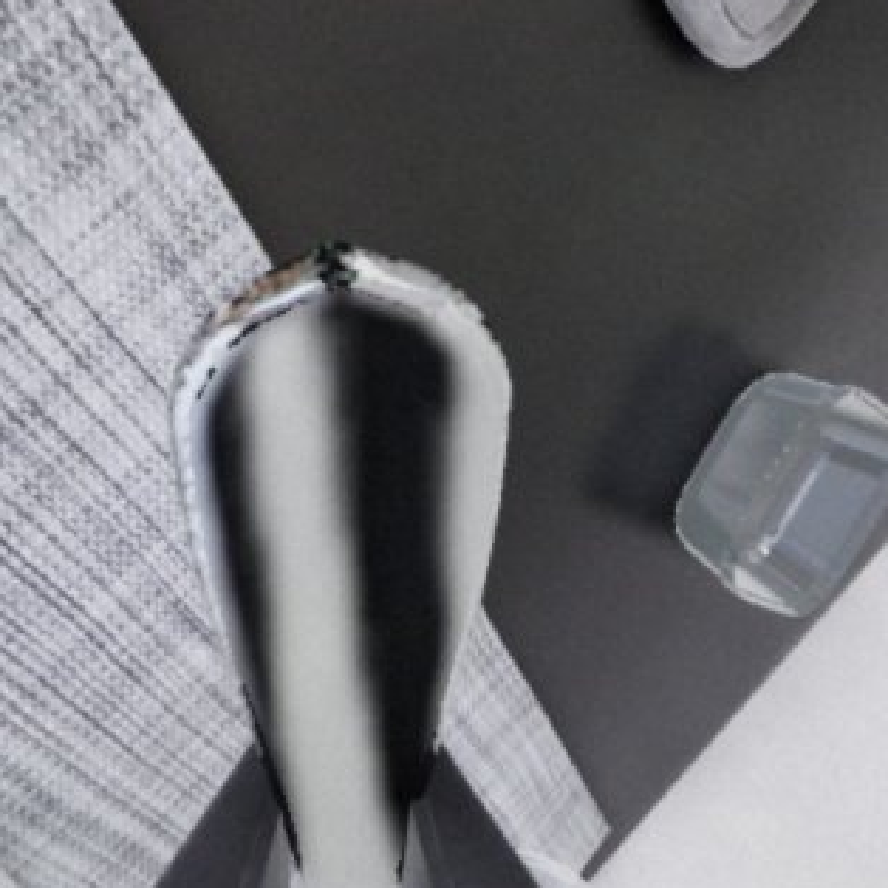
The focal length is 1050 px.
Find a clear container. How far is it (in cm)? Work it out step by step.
Position in the image: (787, 448)
Edge pixels: (729, 588), (850, 387)
Size in pixels = √((850 - 729)² + (588 - 387)²) = 235 px
Actual size ≈ 7.4 cm
Distance from the camera = focal length × actual size / size in pixels = 1050 × 7.4 / 235 = 33.1 cm
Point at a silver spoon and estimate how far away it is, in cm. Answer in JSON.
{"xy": [343, 521], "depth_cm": 4.5}
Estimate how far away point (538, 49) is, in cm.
25.0
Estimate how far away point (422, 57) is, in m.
0.233
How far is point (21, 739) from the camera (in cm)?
24.7
